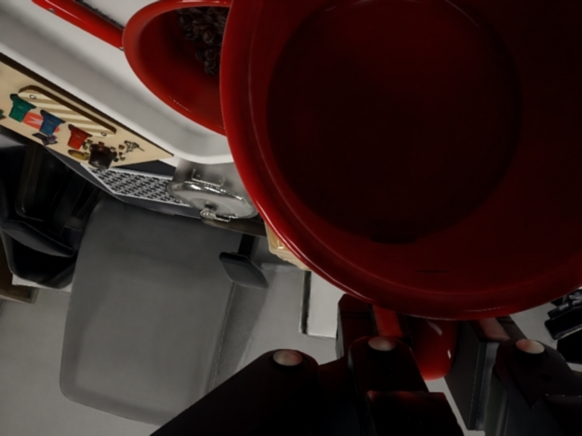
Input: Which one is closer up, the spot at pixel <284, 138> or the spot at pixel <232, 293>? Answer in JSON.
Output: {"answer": "spot at pixel <284, 138>"}
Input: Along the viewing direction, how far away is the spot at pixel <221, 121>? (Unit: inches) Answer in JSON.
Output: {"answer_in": 16.3}
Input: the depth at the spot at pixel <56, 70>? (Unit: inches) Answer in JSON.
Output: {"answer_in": 18.7}
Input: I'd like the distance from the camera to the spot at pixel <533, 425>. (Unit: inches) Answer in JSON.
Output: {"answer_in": 4.0}
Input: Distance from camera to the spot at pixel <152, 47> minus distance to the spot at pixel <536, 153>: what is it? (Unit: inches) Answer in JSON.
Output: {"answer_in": 7.1}
